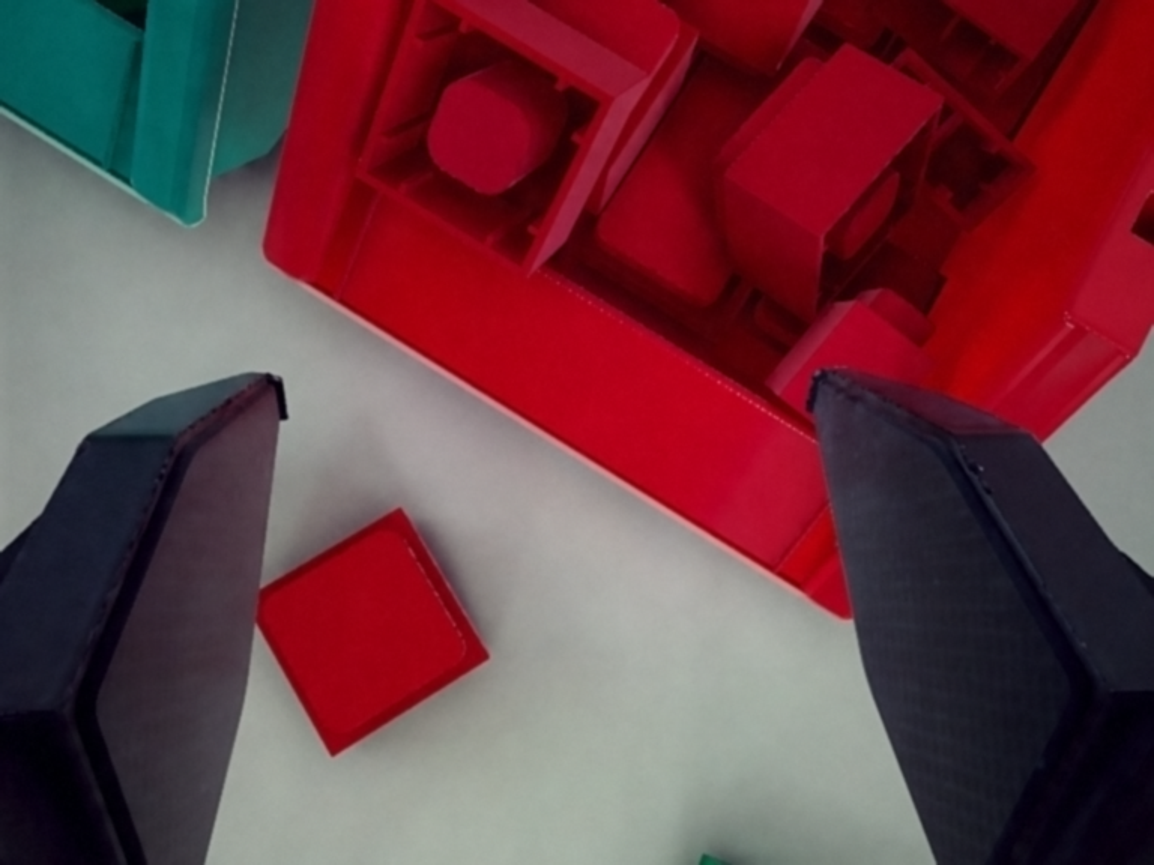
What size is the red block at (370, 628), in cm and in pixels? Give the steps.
Real size: about 3.1 cm
Opposite edges: (287, 678), (447, 584)
Size in pixels = sqrt((447 - 287)^2 + (678 - 584)^2) = 186 px
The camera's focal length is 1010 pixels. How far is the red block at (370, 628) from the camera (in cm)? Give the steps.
Distance from the camera = focal length * real size / size in pixels = 1010 * 3.1 / 186 = 16.8 cm
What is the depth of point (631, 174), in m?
0.185
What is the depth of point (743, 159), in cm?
15.8
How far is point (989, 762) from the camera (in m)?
0.069
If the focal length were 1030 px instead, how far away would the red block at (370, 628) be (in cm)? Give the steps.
Distance from the camera = focal length * real size / size in pixels = 1030 * 3.1 / 186 = 17.2 cm
